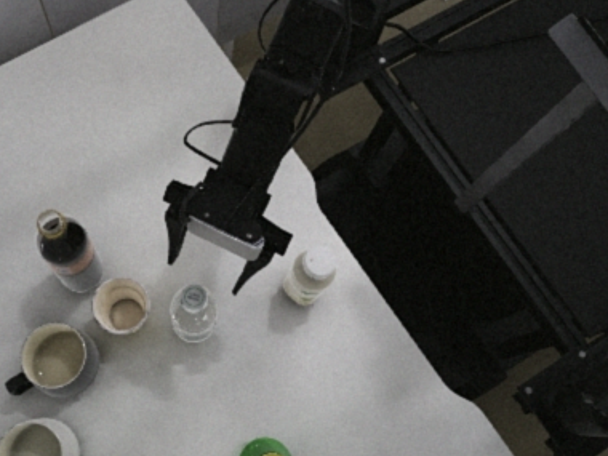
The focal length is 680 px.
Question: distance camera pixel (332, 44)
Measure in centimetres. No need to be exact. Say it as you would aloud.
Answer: Sixty-five centimetres

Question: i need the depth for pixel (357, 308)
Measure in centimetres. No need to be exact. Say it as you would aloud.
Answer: Ninety-nine centimetres

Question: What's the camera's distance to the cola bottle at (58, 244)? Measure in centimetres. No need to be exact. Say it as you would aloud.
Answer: Seventy-four centimetres

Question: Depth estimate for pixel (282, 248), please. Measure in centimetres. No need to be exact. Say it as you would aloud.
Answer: Seventy-three centimetres

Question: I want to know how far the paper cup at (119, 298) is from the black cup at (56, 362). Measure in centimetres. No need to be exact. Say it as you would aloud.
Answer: Twelve centimetres

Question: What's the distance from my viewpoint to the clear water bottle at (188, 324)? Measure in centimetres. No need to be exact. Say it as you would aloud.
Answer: Eighty-two centimetres

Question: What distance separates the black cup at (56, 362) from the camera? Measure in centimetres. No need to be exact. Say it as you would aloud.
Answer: Ninety centimetres

